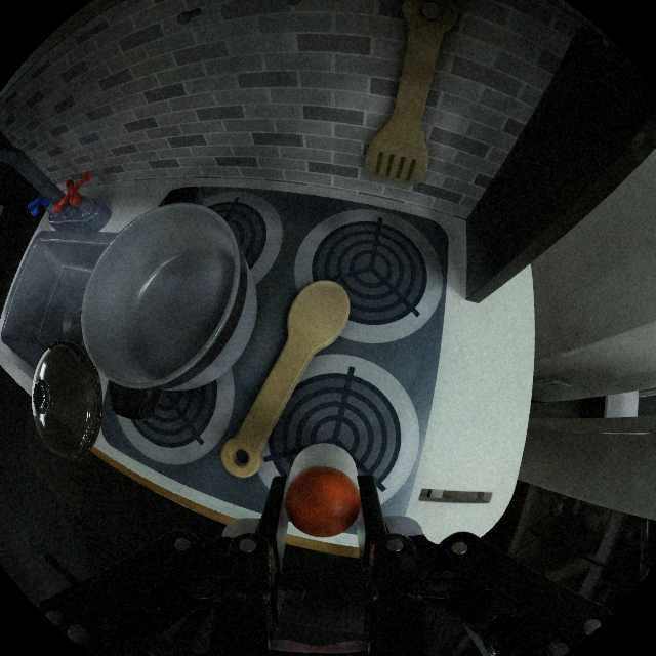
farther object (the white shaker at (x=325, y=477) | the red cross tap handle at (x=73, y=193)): the red cross tap handle
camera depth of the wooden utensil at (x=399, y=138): 0.15 m
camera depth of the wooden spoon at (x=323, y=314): 0.19 m
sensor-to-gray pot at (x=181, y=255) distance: 0.21 m
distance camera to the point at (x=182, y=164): 0.22 m
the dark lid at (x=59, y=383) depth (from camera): 0.16 m
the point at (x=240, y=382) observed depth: 0.19 m
